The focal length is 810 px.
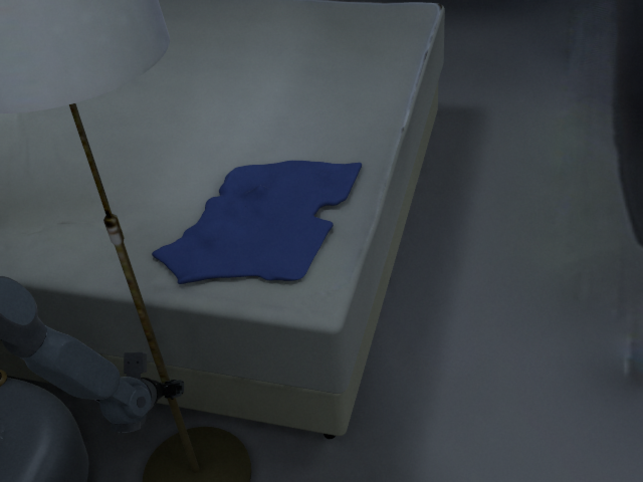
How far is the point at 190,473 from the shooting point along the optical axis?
207.6 centimetres

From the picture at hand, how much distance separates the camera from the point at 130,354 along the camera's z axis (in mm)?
1676

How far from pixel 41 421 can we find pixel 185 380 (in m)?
0.351

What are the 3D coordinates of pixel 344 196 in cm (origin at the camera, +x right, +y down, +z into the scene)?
(5.7, -11.3, 205.1)

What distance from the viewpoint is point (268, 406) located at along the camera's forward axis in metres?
2.024

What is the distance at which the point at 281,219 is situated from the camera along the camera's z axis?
6.574 feet

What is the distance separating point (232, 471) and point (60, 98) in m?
1.188

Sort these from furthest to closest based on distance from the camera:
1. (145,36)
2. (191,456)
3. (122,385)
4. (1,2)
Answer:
1. (191,456)
2. (122,385)
3. (145,36)
4. (1,2)

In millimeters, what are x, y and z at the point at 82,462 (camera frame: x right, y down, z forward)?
(-586, 544, 1995)

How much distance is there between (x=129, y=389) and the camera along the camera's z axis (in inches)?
61.62

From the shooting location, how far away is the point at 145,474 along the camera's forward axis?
6.872 ft

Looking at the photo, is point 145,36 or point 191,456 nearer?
point 145,36

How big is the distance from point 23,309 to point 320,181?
0.930 metres

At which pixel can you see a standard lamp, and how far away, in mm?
[76,61], 1201 mm

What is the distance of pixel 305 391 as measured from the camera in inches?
76.39

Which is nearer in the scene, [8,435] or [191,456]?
[8,435]

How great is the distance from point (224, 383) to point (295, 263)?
1.200 feet

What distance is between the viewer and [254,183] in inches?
83.49
